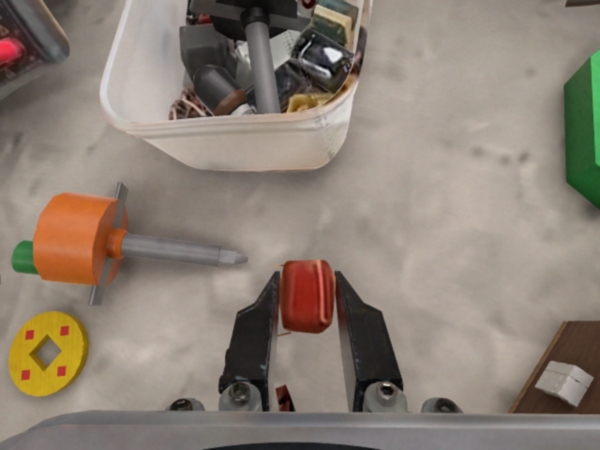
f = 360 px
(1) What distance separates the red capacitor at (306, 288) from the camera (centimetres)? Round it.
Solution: roughly 14 cm
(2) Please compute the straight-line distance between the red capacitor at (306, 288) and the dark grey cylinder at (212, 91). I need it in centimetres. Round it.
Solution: roughly 11 cm
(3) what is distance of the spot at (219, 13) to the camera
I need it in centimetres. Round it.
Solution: roughly 18 cm
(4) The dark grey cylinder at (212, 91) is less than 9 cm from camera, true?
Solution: no
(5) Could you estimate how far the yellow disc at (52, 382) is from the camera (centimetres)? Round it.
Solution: roughly 19 cm
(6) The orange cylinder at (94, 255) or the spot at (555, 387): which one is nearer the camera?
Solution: the spot at (555, 387)
